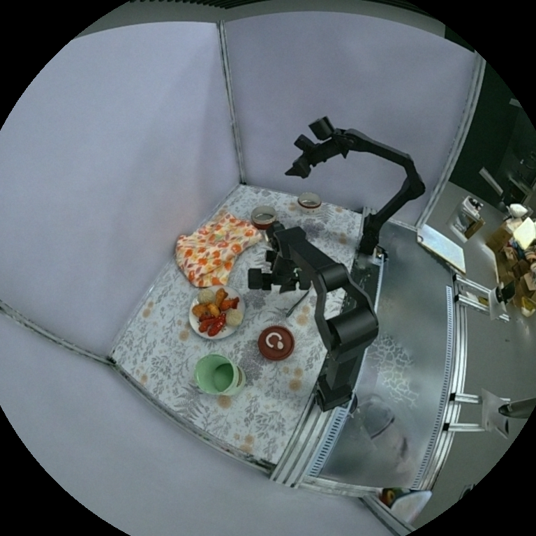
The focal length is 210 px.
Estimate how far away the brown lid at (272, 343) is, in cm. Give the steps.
Actual size ≈ 11.2 cm
Opposite edges: (258, 343), (294, 343)
Apparent size = 294 - 258 = 36 px
Distance from the camera = focal length * actual size / apparent size = 210 * 11.2 / 36 = 65.3 cm
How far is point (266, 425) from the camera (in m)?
0.484
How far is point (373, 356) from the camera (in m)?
0.575
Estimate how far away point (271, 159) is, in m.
1.019
